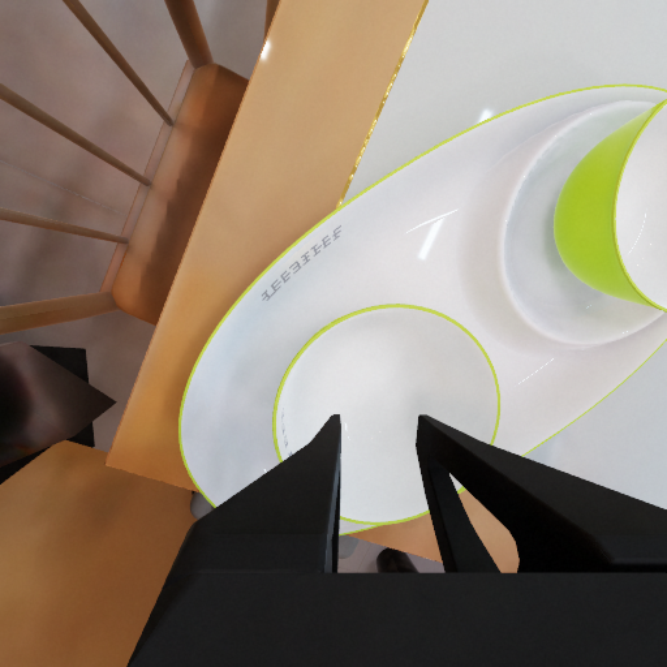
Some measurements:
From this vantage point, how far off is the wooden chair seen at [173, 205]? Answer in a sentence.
The wooden chair seen at [173, 205] sits about 47.1 centimetres away.
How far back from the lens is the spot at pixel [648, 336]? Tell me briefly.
Depth: 22.6 centimetres.
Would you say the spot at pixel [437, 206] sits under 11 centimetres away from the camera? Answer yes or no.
No
